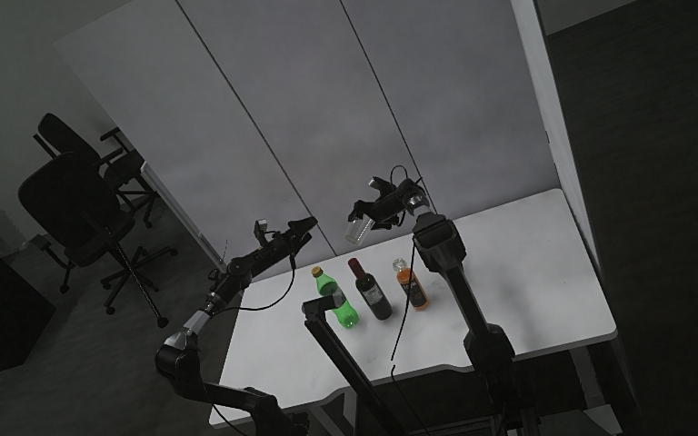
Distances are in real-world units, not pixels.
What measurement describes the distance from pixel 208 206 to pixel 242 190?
0.15 m

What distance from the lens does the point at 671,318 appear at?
7.110 feet

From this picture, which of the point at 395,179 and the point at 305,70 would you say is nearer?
the point at 305,70

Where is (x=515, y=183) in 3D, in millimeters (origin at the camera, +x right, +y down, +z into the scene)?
(540, -113, 1856)

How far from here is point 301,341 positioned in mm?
1841

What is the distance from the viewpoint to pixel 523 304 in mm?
1563

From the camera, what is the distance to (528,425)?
129.4cm

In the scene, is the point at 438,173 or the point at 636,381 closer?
the point at 438,173

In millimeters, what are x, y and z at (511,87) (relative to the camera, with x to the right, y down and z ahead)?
(468, -376, 1651)

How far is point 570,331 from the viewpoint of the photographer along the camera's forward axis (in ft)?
4.71

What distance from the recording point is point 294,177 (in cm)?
188.5

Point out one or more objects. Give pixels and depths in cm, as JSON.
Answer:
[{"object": "green plastic soda bottle", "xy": [326, 285], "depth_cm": 168.9}, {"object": "wine bottle", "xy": [380, 310], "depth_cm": 172.2}]

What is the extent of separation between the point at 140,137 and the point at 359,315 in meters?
0.90

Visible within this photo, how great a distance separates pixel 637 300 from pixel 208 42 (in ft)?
6.16

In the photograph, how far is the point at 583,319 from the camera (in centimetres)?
144.7

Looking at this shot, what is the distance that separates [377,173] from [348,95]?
0.942 ft

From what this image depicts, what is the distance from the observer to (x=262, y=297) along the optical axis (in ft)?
6.92
